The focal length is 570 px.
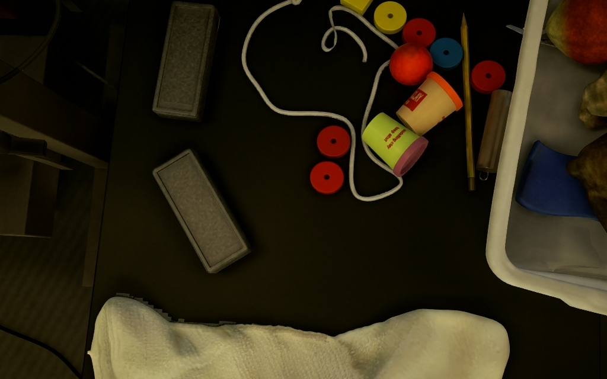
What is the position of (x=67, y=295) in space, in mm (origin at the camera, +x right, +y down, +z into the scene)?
(-561, 253, 1362)

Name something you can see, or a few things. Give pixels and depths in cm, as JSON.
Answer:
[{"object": "blue disc", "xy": [451, 51], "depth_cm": 61.4}, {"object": "red rounded toy", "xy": [408, 61], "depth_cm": 58.1}, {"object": "white cord", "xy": [369, 198], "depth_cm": 60.4}, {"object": "modelling clay tub", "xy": [386, 138], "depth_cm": 57.6}, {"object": "grey block", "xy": [219, 221], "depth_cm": 59.1}]

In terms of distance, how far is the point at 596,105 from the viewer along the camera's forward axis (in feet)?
1.816

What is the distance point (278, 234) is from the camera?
61.2 centimetres

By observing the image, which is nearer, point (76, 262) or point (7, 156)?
point (7, 156)

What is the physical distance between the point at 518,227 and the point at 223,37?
381mm

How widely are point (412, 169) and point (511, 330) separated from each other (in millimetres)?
192

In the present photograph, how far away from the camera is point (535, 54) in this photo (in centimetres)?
51.8

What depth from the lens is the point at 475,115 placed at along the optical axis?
61.4cm

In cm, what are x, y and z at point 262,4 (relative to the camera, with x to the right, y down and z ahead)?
(-4.7, -21.0, 64.9)

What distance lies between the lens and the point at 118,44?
131.4 cm

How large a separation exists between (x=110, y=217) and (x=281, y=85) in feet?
0.777

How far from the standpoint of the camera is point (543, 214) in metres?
0.589

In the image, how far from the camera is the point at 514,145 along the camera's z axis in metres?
0.508

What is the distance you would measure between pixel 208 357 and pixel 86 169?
0.955m

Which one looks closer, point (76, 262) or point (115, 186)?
point (115, 186)

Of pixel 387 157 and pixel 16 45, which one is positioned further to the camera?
pixel 16 45

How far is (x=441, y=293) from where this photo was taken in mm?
591
